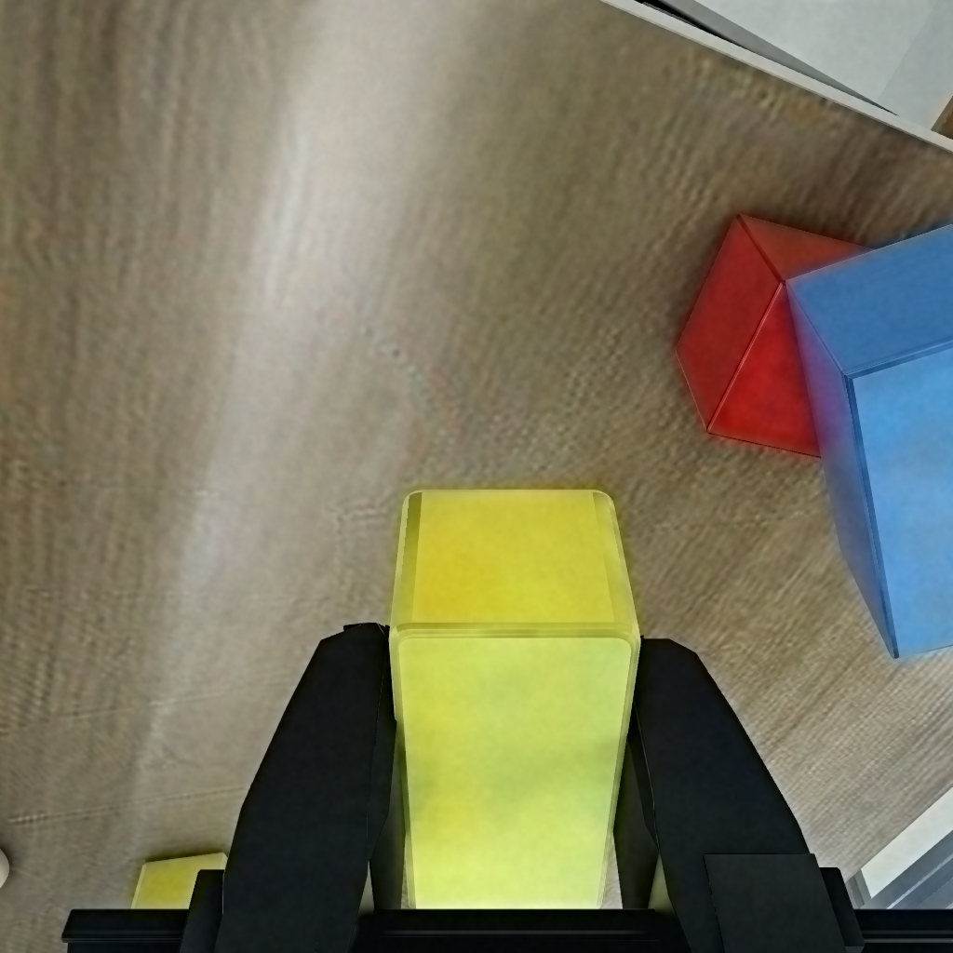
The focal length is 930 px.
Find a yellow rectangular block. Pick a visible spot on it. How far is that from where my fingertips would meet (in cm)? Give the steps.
Where the fingertips would meet: pixel (506, 684), depth ≈ 13.8 cm
Yellow rectangular block: pixel (516, 716), depth ≈ 11.4 cm
Forward = object depth - fingertip depth = 11.4 - 13.8 = -2.4 cm
Right of the fingertips ≈ 0.1 cm
Down from the fingertips ≈ -0.1 cm
Total distance = √(forward² + right² + down²) = √((-2.4)² + 0.1² + (-0.1)²) = 2.4 cm
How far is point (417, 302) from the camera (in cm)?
18.4
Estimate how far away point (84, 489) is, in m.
0.21
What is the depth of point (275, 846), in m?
0.10
